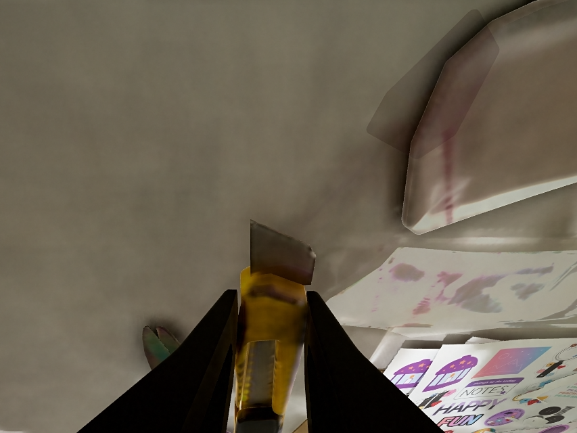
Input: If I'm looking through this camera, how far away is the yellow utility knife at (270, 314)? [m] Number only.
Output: 0.099
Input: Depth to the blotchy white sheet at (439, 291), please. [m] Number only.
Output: 0.181
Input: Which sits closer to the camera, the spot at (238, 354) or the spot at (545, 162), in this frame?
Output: spot at (238, 354)
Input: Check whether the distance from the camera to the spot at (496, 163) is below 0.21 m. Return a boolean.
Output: true
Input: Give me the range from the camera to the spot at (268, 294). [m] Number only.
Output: 0.094
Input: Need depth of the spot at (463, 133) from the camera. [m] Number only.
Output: 0.118
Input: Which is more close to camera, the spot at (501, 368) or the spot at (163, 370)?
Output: spot at (163, 370)
